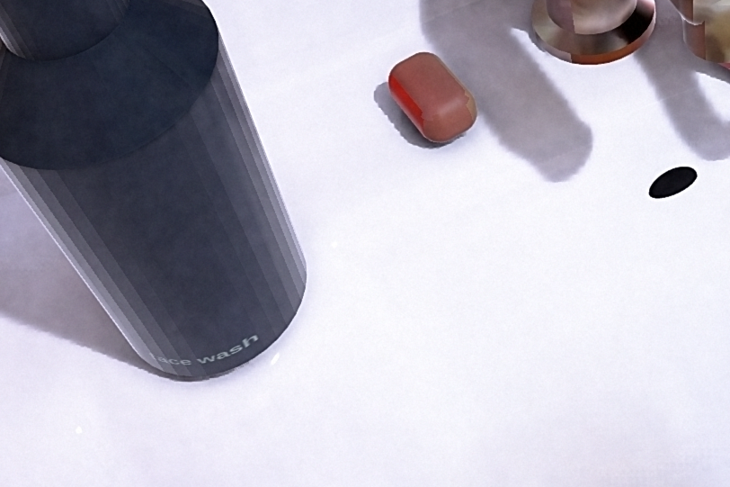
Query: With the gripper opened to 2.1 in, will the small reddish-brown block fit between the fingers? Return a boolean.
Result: True
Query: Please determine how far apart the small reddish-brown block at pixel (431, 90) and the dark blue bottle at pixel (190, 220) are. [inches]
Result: About 4.9 in
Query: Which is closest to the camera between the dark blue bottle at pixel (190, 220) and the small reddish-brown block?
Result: The dark blue bottle
